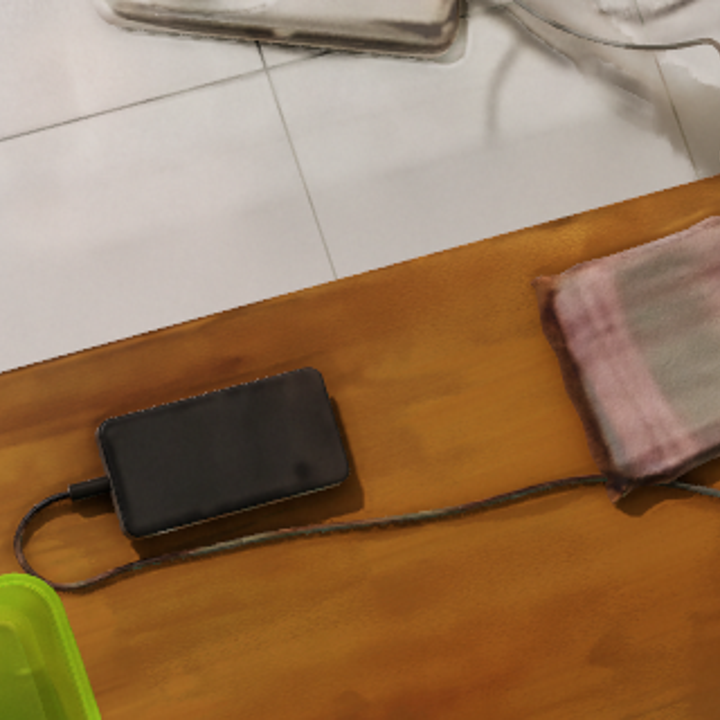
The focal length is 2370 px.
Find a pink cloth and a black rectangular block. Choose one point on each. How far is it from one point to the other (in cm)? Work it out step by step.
Pink cloth: at (689, 370), depth ≈ 157.0 cm
Black rectangular block: at (226, 464), depth ≈ 150.2 cm
Difference across the image ≈ 31.4 cm
Depth difference = 157.0 − 150.2 = 6.8 cm
Straight-line distance = √(difference across the image² + depth difference²) = √(31.4² + 6.8²) = 32.1 cm
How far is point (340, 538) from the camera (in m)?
1.528
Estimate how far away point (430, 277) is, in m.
1.572
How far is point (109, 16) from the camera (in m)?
2.359
